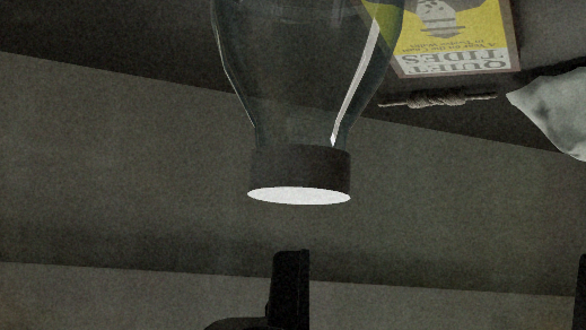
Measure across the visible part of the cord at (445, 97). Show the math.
Physical size: about 12.4 cm
Edges: (377, 103), (498, 94)
Apparent size = sqrt((498 - 377)^2 + (103 - 94)^2) = 121 px
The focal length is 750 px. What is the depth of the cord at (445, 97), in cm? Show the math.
Distance from the camera = focal length * physical size / apparent size = 750 * 12.4 / 121 = 76.9 cm
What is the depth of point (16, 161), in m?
1.07
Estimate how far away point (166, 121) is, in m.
1.17
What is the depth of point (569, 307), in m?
1.35
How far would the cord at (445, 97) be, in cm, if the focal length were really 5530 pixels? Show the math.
Distance from the camera = focal length * physical size / apparent size = 5530 * 12.4 / 121 = 566.7 cm
